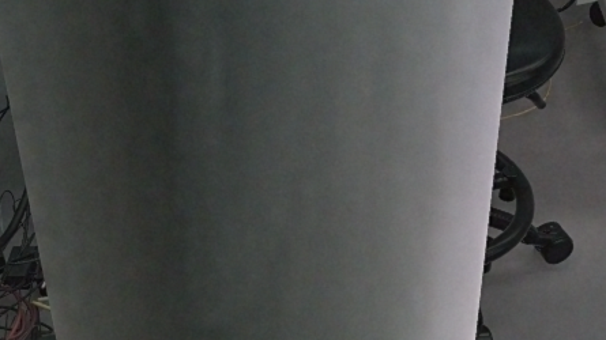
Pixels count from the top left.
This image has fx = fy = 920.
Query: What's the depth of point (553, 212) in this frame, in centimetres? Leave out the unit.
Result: 153.1
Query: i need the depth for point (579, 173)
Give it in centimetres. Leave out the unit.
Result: 161.1
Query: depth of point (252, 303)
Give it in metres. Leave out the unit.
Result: 0.030
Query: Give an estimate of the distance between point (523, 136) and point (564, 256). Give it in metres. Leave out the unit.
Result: 0.337
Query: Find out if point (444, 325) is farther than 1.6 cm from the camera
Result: yes
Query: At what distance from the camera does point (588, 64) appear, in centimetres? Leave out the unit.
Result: 188.8
